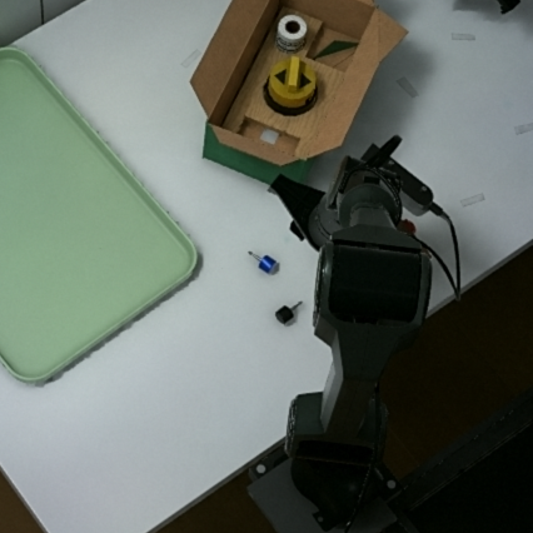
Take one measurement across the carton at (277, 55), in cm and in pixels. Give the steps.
Actual size ≈ 18.9 cm
Edges: (219, 25), (362, 100)
Size in pixels = √((362 − 219)² + (100 − 25)²) = 161 px
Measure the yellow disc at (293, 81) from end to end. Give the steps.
Actual size ≈ 5.9 cm
Edges: (274, 101), (308, 66)
Size in pixels = √((308 − 274)² + (101 − 66)²) = 49 px
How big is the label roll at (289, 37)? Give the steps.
Actual size ≈ 4.8 cm
Edges: (286, 53), (295, 15)
Size in pixels = √((295 − 286)² + (53 − 15)²) = 39 px
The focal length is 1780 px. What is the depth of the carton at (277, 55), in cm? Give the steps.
Depth = focal length × actual size ÷ size in pixels = 1780 × 18.9 ÷ 161 = 209.0 cm
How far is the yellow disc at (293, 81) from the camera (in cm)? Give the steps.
Depth = focal length × actual size ÷ size in pixels = 1780 × 5.9 ÷ 49 = 214.3 cm
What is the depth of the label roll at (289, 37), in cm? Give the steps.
Depth = focal length × actual size ÷ size in pixels = 1780 × 4.8 ÷ 39 = 219.1 cm
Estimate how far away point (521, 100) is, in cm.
218.8
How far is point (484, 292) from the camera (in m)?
2.90
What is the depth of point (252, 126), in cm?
214.8
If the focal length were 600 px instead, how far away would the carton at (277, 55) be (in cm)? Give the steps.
Depth = focal length × actual size ÷ size in pixels = 600 × 18.9 ÷ 161 = 70.4 cm
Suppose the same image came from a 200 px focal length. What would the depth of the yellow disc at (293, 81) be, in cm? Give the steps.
Depth = focal length × actual size ÷ size in pixels = 200 × 5.9 ÷ 49 = 24.1 cm
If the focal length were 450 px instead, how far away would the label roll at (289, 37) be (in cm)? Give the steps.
Depth = focal length × actual size ÷ size in pixels = 450 × 4.8 ÷ 39 = 55.4 cm
